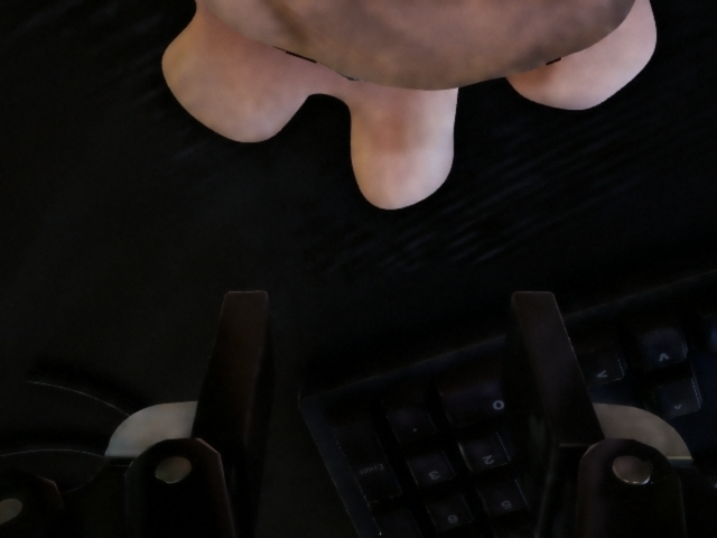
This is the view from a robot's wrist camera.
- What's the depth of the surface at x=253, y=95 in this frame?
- 0.214 meters
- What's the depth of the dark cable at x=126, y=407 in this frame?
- 0.287 meters
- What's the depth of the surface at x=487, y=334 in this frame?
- 0.251 meters
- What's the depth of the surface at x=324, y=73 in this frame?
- 0.211 meters
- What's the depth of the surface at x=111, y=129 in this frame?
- 0.247 meters
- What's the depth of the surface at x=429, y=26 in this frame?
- 0.144 meters
